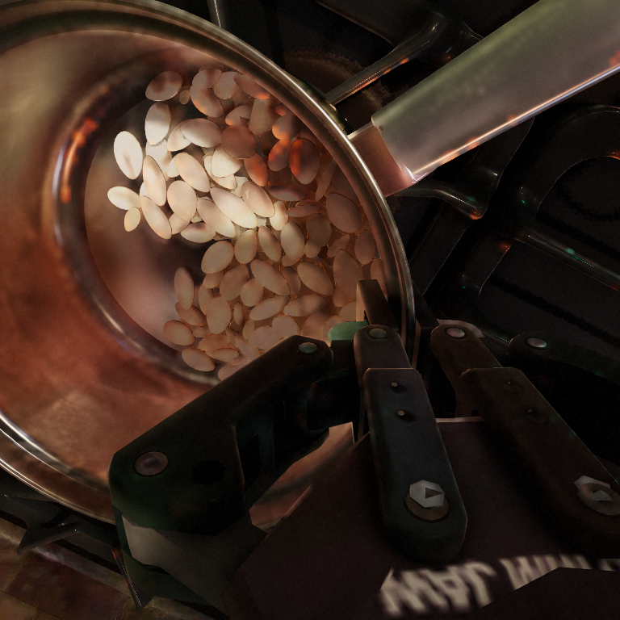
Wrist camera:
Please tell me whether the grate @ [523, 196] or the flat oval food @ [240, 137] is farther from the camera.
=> the grate
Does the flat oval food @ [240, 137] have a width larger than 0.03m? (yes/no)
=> no
